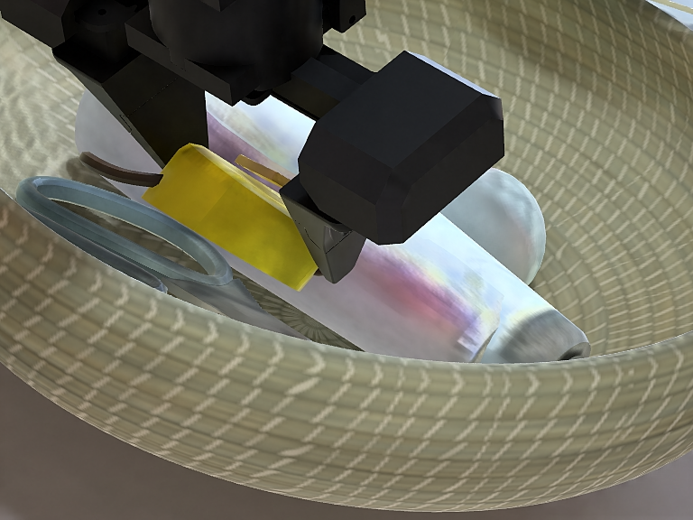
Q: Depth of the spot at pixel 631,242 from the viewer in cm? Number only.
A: 114.4
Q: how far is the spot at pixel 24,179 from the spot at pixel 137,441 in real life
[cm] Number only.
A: 17.6
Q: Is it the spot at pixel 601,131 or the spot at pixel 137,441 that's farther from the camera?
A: spot at pixel 601,131
